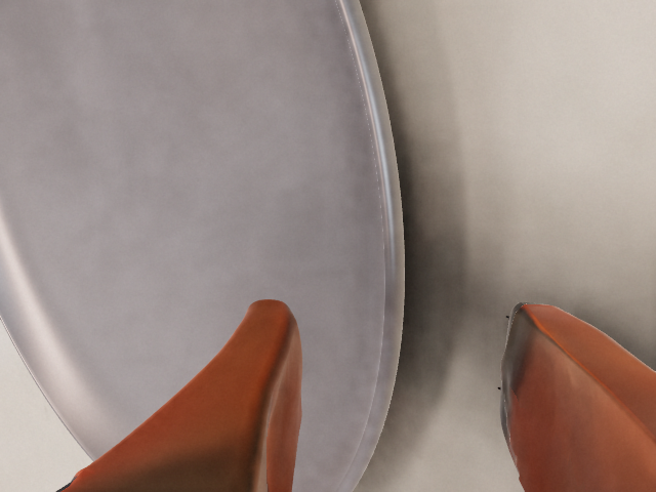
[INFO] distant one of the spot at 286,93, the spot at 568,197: The spot at 286,93.
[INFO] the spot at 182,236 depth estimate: 19.0 cm.
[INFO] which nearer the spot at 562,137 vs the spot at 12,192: The spot at 562,137.
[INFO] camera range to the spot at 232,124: 15.8 cm.
